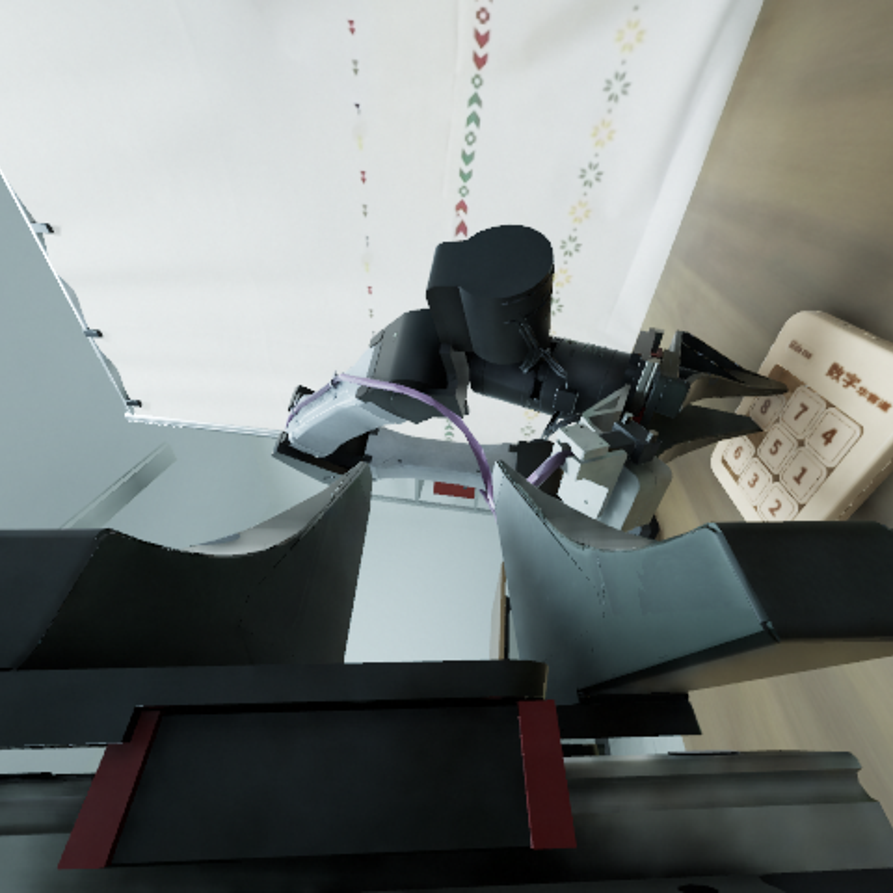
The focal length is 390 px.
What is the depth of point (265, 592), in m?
0.07
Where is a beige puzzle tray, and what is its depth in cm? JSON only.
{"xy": [838, 361], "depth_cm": 22.2}
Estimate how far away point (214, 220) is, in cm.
56.9
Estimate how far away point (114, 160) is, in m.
0.53
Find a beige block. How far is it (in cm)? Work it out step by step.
Pixel: (802, 466)
Edges: (788, 492), (817, 457)
Apparent size = sqrt((817 - 788)^2 + (492 - 457)^2) = 45 px
True size ≈ 2.7 cm
Depth = focal length * true size / apparent size = 390 * 2.7 / 45 = 23.4 cm
